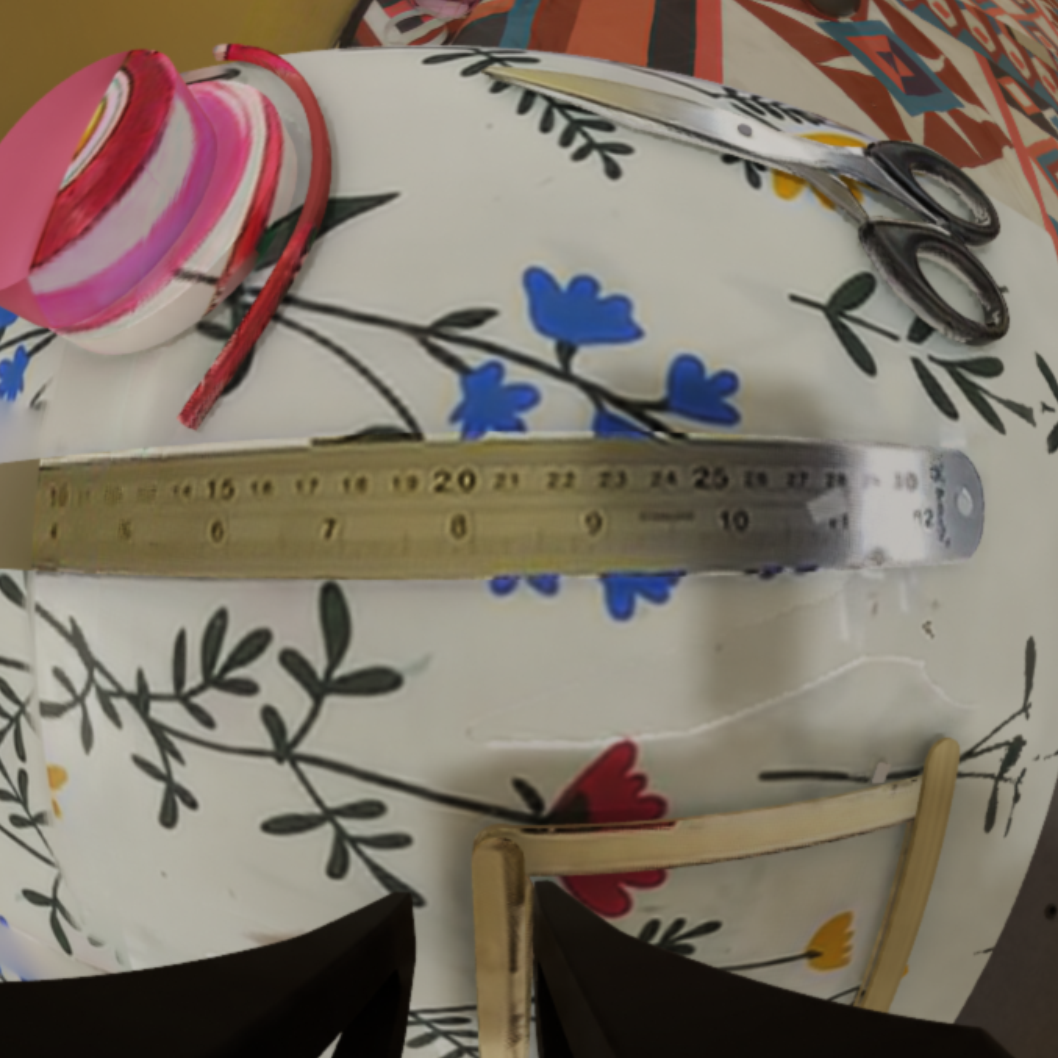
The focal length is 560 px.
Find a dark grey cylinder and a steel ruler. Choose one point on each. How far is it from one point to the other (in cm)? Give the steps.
Dark grey cylinder: at (846, 0), depth ≈ 32.3 cm
Steel ruler: at (63, 502), depth ≈ 10.7 cm
Offset across the image ≈ 71.8 cm
Depth offset = 32.3 − 10.7 = 21.6 cm
Distance = √(offset across the image² + depth offset²) = √(71.8² + 21.6²) = 75.0 cm
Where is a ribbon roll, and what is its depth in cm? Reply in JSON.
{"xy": [175, 288], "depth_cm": 10.0}
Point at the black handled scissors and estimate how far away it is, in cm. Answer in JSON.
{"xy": [736, 132], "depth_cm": 11.1}
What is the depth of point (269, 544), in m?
0.107
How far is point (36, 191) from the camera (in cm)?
7.8
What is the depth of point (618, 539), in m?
0.107
